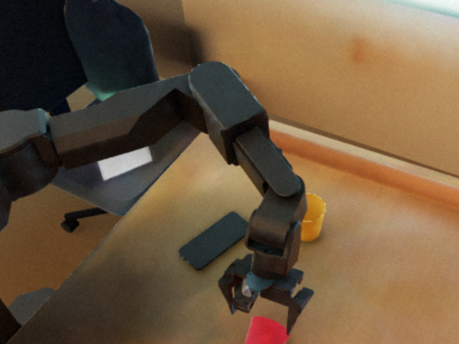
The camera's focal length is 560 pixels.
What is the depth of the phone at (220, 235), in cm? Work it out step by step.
True size: about 15.9 cm
Opposite edges: (186, 261), (244, 219)
Size in the image = sqrt((244 - 186)^2 + (261 - 219)^2) = 72 px
Depth = focal length * true size / size in the image = 560 * 15.9 / 72 = 123.7 cm
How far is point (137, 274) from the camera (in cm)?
114.6
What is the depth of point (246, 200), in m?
1.276
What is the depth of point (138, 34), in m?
1.740
